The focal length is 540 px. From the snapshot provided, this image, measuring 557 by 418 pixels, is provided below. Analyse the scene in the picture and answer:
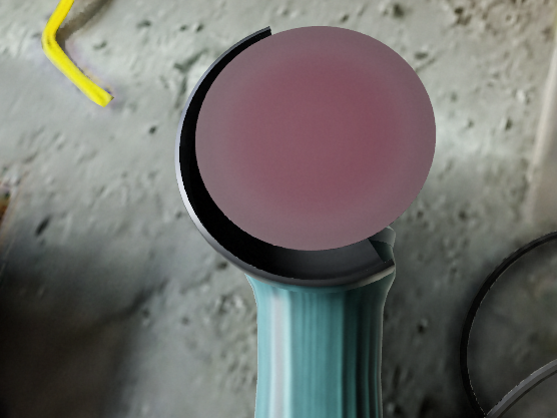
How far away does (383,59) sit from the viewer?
20.8 cm

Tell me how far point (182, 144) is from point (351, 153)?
0.073 meters

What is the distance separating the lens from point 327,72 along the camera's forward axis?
209 millimetres

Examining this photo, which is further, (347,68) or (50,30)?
(50,30)

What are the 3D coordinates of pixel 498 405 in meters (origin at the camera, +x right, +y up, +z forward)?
(0.098, -0.087, 0.242)

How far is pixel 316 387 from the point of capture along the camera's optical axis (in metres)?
0.218

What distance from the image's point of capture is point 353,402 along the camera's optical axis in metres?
0.218

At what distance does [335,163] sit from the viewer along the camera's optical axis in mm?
199

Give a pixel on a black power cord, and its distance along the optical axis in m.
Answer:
(545, 370), 0.235 m

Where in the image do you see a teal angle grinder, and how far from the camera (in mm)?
[345,126], 203 mm

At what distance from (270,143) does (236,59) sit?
0.039 meters

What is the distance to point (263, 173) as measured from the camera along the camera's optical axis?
0.662 ft

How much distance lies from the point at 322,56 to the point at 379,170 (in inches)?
2.03

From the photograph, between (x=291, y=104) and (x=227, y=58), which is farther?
(x=227, y=58)

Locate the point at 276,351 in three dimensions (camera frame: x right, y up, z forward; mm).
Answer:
(-1, -59, 227)

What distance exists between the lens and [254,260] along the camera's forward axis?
0.747 feet

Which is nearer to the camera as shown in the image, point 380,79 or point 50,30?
point 380,79

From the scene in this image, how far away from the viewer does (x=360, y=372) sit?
0.222m

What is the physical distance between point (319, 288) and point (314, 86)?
0.076 m
